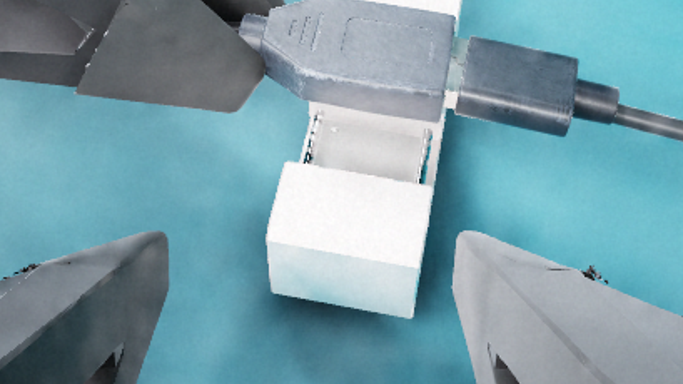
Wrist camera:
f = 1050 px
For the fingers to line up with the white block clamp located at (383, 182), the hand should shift 11 millimetres right.
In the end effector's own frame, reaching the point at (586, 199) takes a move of 51 millimetres right, 12 millimetres down and 37 millimetres forward.
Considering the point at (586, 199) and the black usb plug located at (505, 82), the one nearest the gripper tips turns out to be the black usb plug located at (505, 82).
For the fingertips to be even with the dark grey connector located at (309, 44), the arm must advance 22 millimetres.
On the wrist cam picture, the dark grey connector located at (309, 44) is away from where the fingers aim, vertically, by 26 millimetres up.
